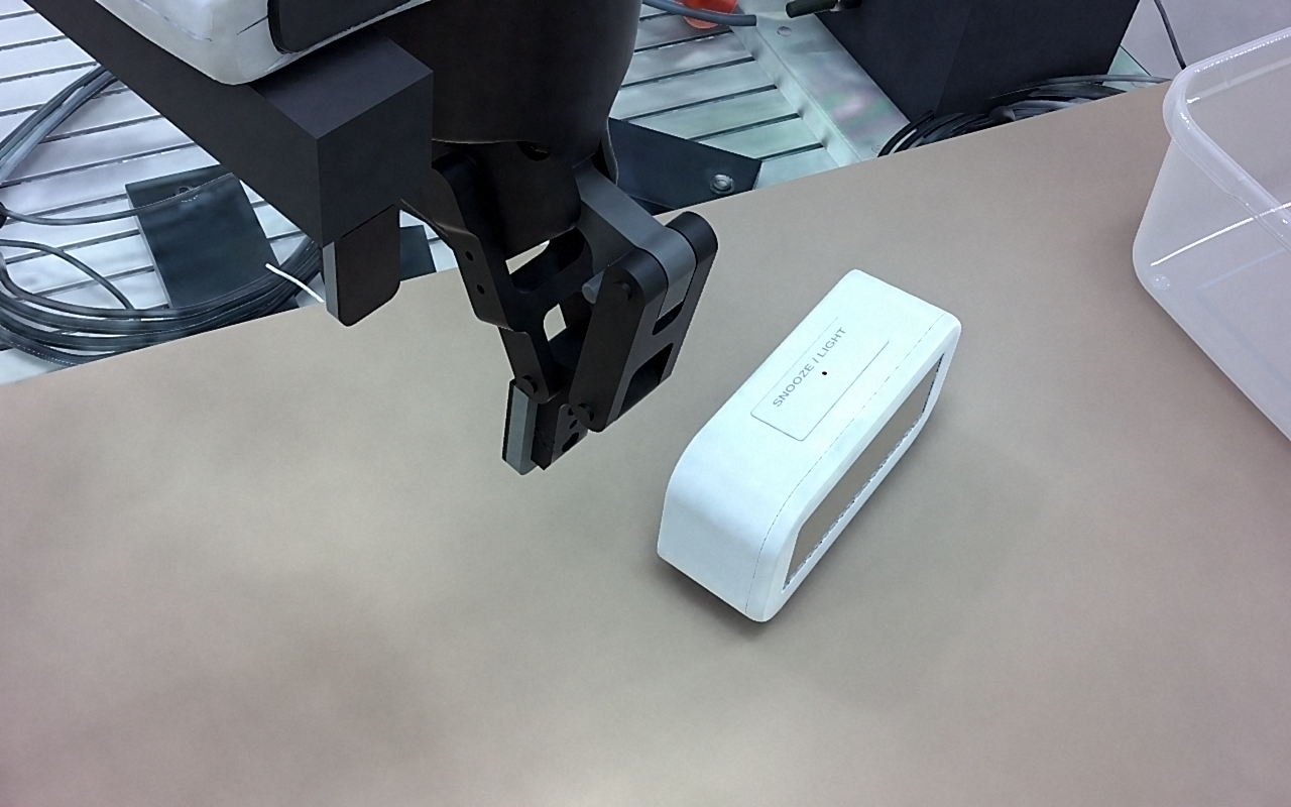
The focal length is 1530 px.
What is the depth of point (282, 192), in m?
0.258
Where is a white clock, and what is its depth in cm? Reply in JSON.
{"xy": [802, 420], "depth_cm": 53.4}
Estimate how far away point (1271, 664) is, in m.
0.578
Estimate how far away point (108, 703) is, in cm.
51.2
